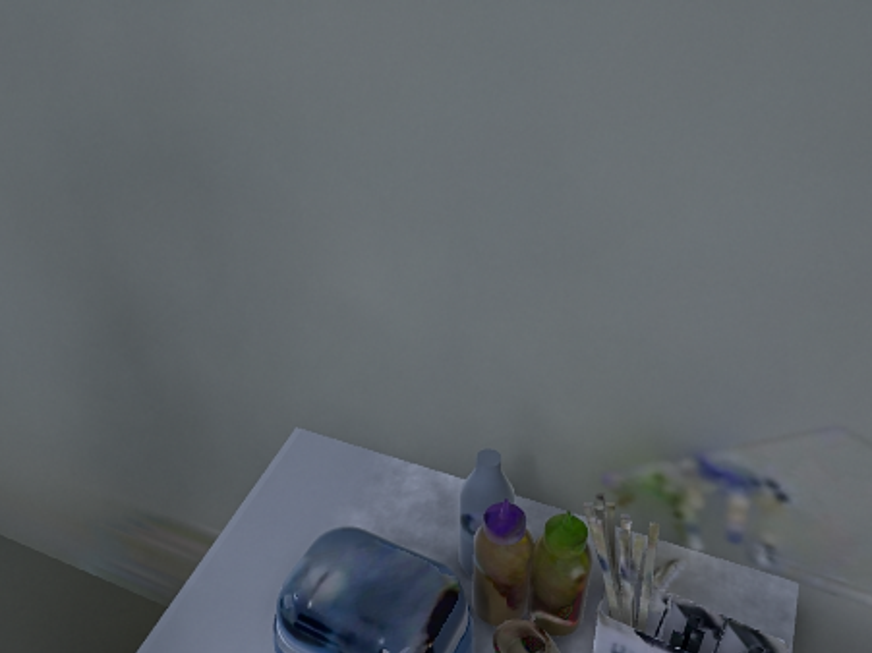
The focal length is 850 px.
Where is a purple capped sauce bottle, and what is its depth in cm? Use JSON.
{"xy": [501, 582], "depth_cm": 95.4}
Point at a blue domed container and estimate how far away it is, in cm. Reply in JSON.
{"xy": [360, 613], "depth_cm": 87.5}
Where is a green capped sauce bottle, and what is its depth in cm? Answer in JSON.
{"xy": [557, 605], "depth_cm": 95.6}
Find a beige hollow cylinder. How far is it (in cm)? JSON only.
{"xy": [528, 642], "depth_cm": 96.1}
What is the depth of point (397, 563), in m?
0.919
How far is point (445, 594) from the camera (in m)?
0.891
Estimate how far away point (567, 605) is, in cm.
95.5
